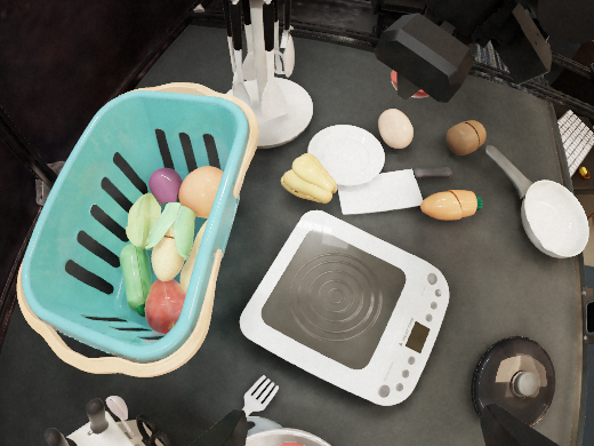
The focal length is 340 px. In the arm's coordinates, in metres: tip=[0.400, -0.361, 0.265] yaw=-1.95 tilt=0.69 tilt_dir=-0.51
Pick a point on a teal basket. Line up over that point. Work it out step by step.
Teal basket: at (226, 121)
Spot straight below the gripper: (327, 394)
Error right in the picture ≈ -0.112 m
Error up in the picture ≈ 0.237 m
Picture right, in the arm's axes = (cos(yaw), sin(yaw)) = (cos(-1.95), sin(-1.95)) = (-0.370, -0.929)
Picture up, in the arm's axes = (-sin(yaw), cos(yaw)) = (0.929, -0.370)
Move = error right * picture right + error up * picture up = -0.112 * (-0.370, -0.929) + 0.237 * (0.929, -0.370) = (0.262, 0.016) m
New position = tip + move = (0.400, -0.361) + (0.262, 0.016) = (0.662, -0.345) m
Distance to move = sqrt(0.262^2 + 0.016^2) = 0.262 m
Already lined up (within 0.02 m)? 0.262 >= 0.02, so no
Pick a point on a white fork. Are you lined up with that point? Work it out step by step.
White fork: at (248, 407)
Spot straight below the gripper: (327, 394)
Error right in the picture ≈ -0.078 m
Error up in the picture ≈ -0.018 m
Picture right, in the arm's axes = (cos(yaw), sin(yaw)) = (cos(-1.95), sin(-1.95)) = (-0.370, -0.929)
Picture up, in the arm's axes = (-sin(yaw), cos(yaw)) = (0.929, -0.370)
Move = error right * picture right + error up * picture up = -0.078 * (-0.370, -0.929) + (-0.018) * (0.929, -0.370) = (0.012, 0.079) m
New position = tip + move = (0.400, -0.361) + (0.012, 0.079) = (0.412, -0.282) m
Distance to move = sqrt(0.012^2 + 0.079^2) = 0.080 m
Lined up (within 0.02 m)? 0.080 >= 0.02, so no
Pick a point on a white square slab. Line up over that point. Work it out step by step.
White square slab: at (358, 285)
Spot straight below the gripper: (327, 394)
Error right in the picture ≈ 0.026 m
Error up in the picture ≈ 0.108 m
Picture right, in the arm's axes = (cos(yaw), sin(yaw)) = (cos(-1.95), sin(-1.95)) = (-0.370, -0.929)
Picture up, in the arm's axes = (-sin(yaw), cos(yaw)) = (0.929, -0.370)
Move = error right * picture right + error up * picture up = 0.026 * (-0.370, -0.929) + 0.108 * (0.929, -0.370) = (0.091, -0.064) m
New position = tip + move = (0.400, -0.361) + (0.091, -0.064) = (0.491, -0.425) m
Distance to move = sqrt(0.091^2 + (-0.064)^2) = 0.111 m
Already lined up (within 0.02 m)? 0.111 >= 0.02, so no
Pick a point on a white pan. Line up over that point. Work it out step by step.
White pan: at (553, 232)
Spot straight below the gripper: (327, 394)
Error right in the picture ≈ 0.313 m
Error up in the picture ≈ 0.187 m
Picture right, in the arm's axes = (cos(yaw), sin(yaw)) = (cos(-1.95), sin(-1.95)) = (-0.370, -0.929)
Picture up, in the arm's axes = (-sin(yaw), cos(yaw)) = (0.929, -0.370)
Move = error right * picture right + error up * picture up = 0.313 * (-0.370, -0.929) + 0.187 * (0.929, -0.370) = (0.058, -0.360) m
New position = tip + move = (0.400, -0.361) + (0.058, -0.360) = (0.458, -0.721) m
Distance to move = sqrt(0.058^2 + (-0.360)^2) = 0.365 m
Already lined up (within 0.02 m)? 0.365 >= 0.02, so no
